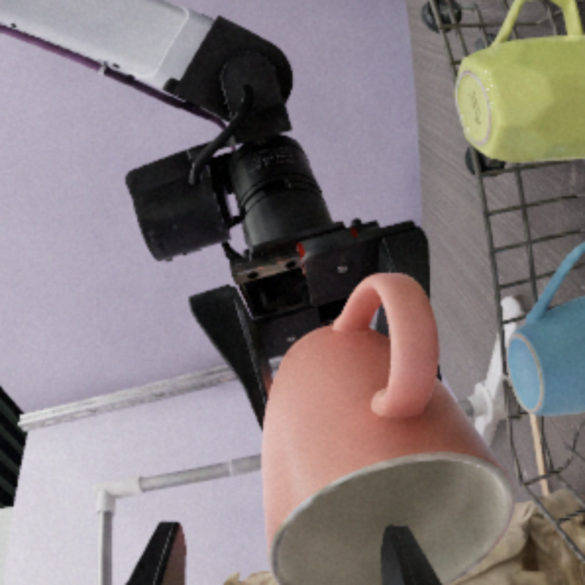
The pink cup near [434, 474] from the grey wire dish rack near [444, 20], distance, in centimetres? Roughly is fine. Don't use digits. Answer: thirty-two centimetres
Quick one: depth of the grey wire dish rack near [444, 20], in centimetres? Roughly is fine. Don't use digits. Answer: thirty centimetres
Depth check: which is nearer the camera, the pink cup near [434, 474] or the yellow green cup near [529, 124]? Answer: the pink cup
Need to know the nearer one: the spot at [456, 540] or the spot at [407, 285]. Answer: the spot at [407, 285]
The spot at [214, 220] vs the spot at [566, 222], which is nearer the lens? Answer: the spot at [214, 220]
